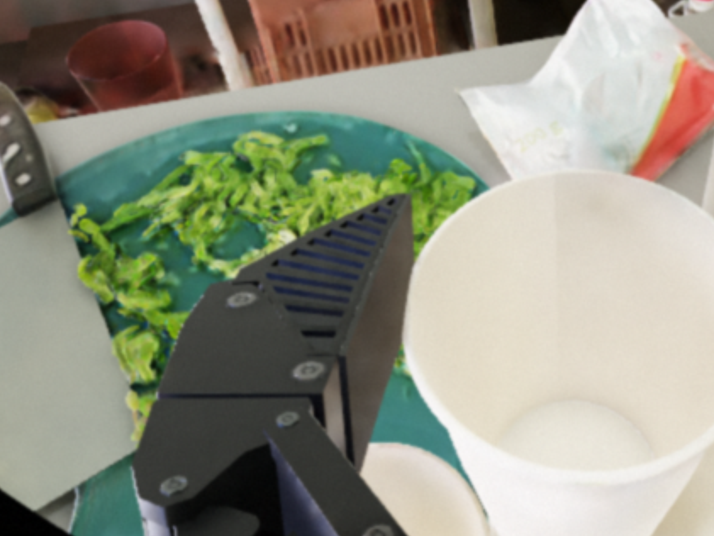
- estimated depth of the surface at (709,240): 196 mm
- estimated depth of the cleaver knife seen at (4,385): 498 mm
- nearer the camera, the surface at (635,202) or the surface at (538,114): the surface at (635,202)
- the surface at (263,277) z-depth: 167 mm
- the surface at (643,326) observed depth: 236 mm
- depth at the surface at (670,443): 245 mm
